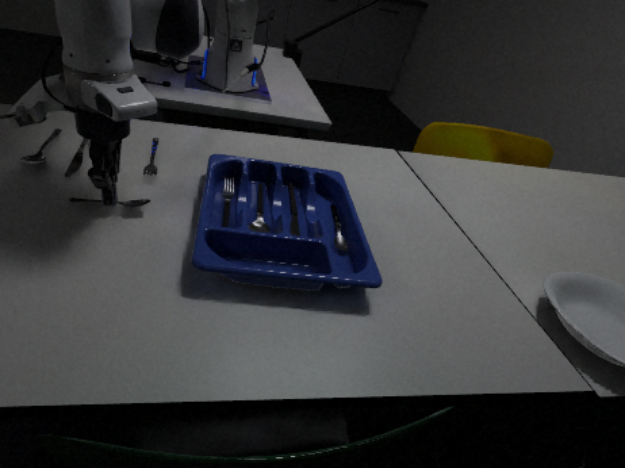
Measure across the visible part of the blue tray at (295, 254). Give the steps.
Physical size ≈ 28.2 cm
Edge pixels: (198, 214), (366, 237)
Size in pixels = √((366 - 198)² + (237 - 214)²) = 170 px
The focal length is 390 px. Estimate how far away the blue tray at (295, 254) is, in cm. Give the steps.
Depth = focal length · physical size / size in pixels = 390 · 28.2 / 170 = 64.7 cm
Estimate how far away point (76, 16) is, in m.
0.457
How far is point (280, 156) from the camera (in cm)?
95.9
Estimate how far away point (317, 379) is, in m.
0.489
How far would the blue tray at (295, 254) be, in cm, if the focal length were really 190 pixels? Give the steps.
Depth = focal length · physical size / size in pixels = 190 · 28.2 / 170 = 31.5 cm
